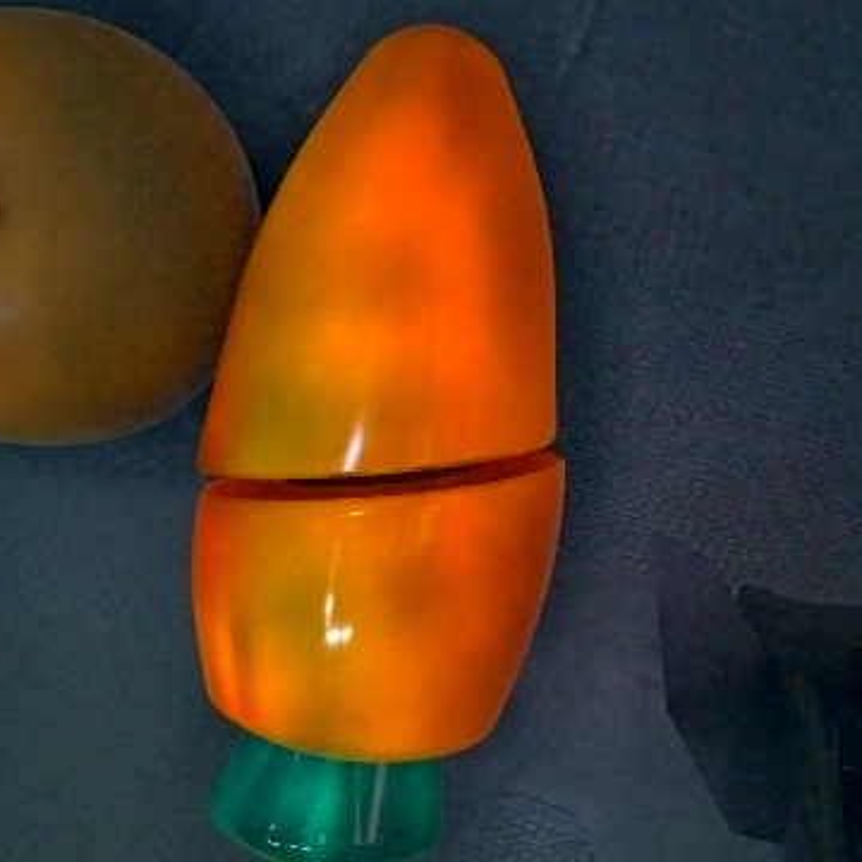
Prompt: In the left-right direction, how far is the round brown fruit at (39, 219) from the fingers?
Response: 3.0 centimeters left

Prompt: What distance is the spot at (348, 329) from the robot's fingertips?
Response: Approx. 2.7 centimeters

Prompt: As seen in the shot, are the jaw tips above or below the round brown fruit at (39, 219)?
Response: Below

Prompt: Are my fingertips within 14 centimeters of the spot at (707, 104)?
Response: Yes

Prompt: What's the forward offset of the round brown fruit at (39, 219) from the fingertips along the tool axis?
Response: Approx. 1.2 centimeters

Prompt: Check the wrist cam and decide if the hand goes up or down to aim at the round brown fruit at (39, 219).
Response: Up

